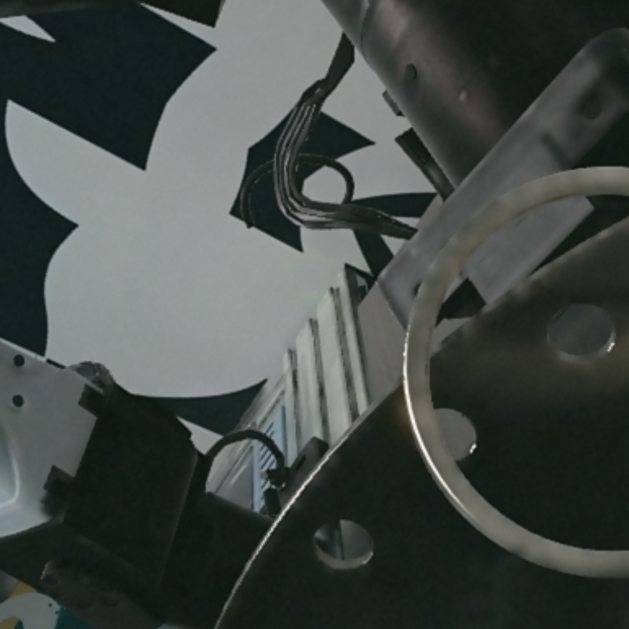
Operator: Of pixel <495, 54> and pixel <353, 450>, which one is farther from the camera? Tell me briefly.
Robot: In this photo, of pixel <353, 450> and pixel <495, 54>, the more distant one is pixel <495, 54>.
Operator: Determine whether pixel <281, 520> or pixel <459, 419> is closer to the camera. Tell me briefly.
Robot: Of pixel <281, 520> and pixel <459, 419>, the camera is closer to pixel <281, 520>.
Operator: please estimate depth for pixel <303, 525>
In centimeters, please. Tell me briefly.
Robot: The depth of pixel <303, 525> is 7.9cm.
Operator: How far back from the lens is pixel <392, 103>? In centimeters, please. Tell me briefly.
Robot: The range from the camera to pixel <392, 103> is 25.1cm.
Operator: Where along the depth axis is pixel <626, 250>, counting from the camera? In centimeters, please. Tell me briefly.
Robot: The depth of pixel <626, 250> is 6.6cm.
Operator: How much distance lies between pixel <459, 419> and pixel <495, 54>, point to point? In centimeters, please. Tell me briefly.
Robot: The actual distance between pixel <459, 419> and pixel <495, 54> is close to 36.5cm.
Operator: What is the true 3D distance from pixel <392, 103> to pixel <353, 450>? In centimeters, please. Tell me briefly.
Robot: The real-world distance between pixel <392, 103> and pixel <353, 450> is approximately 18.6cm.
